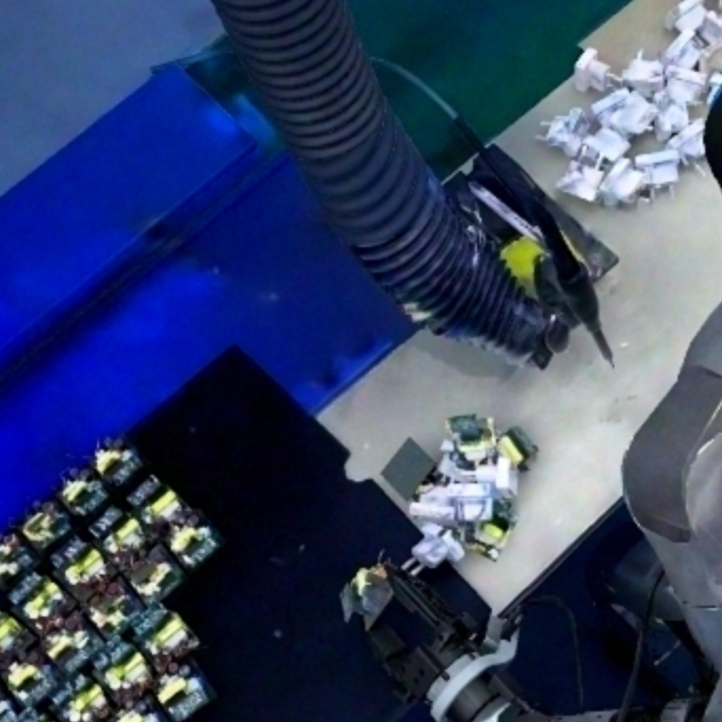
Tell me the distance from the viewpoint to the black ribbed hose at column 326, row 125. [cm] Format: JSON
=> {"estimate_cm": 90.2}
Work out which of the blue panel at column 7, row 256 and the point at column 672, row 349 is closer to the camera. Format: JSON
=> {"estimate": "point at column 672, row 349"}
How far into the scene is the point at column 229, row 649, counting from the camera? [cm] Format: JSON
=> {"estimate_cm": 110.4}
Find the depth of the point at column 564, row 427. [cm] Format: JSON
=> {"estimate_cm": 112.3}
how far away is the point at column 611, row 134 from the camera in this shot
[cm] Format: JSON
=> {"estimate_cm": 121.5}
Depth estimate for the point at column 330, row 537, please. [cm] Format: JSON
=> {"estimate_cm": 112.7}
